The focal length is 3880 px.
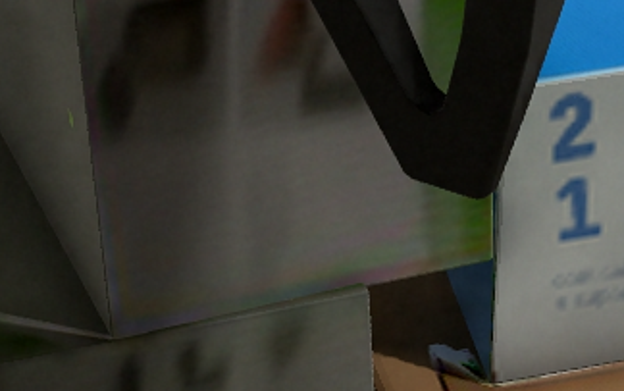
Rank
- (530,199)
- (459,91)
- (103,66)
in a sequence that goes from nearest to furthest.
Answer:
1. (459,91)
2. (103,66)
3. (530,199)

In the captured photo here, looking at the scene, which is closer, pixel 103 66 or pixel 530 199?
pixel 103 66

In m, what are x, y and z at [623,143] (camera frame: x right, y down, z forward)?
(0.058, -0.010, 0.723)

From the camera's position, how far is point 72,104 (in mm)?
685

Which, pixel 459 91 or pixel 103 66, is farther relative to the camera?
pixel 103 66

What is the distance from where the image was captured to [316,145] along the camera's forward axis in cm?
69.0

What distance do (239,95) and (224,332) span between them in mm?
47

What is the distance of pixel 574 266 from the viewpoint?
73.4 centimetres

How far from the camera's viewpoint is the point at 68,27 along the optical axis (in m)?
0.672

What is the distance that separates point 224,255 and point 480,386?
7.2 centimetres

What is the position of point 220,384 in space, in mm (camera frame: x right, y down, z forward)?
(-17, 34, 708)

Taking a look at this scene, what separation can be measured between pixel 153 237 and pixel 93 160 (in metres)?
0.020

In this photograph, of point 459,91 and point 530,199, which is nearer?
point 459,91

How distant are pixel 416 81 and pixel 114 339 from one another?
15.8cm

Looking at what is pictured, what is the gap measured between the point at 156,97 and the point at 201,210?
0.083 feet

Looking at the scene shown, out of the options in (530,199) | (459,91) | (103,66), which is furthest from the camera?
(530,199)

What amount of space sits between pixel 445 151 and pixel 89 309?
0.165 m

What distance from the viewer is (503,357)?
740 millimetres

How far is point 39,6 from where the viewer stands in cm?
69.5

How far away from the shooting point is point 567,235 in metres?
0.730

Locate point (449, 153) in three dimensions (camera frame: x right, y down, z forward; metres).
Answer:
(0.020, -0.006, 0.553)

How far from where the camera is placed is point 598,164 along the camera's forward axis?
0.724 meters

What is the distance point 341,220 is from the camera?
700mm
